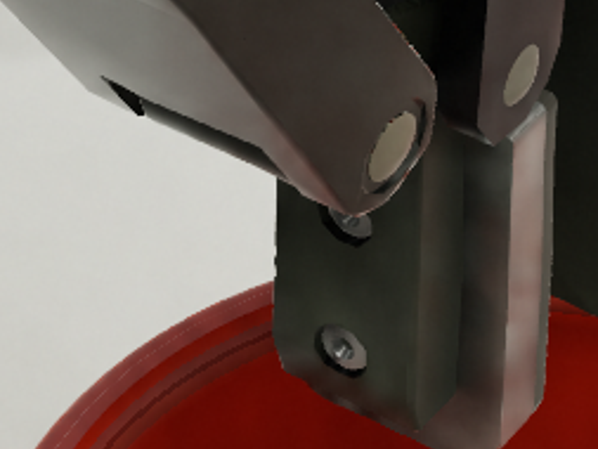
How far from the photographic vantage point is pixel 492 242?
0.459 metres

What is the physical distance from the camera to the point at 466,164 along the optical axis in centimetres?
45.6

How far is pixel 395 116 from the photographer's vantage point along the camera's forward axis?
1.405ft

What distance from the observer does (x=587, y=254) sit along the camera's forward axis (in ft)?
1.598

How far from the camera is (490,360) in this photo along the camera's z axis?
0.468 metres

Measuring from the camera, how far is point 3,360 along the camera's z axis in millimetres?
644

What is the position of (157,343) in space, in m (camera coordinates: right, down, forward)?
(-0.013, 0.011, 0.530)

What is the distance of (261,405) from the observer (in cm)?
53.8

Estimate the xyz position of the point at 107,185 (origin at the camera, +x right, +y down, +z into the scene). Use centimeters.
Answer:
(-2.2, -0.4, 66.5)

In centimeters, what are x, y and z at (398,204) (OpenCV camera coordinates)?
(0.8, -0.2, 45.2)

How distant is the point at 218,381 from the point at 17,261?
0.126 m

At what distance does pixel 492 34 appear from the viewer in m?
0.437

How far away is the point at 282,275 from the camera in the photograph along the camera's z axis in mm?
466
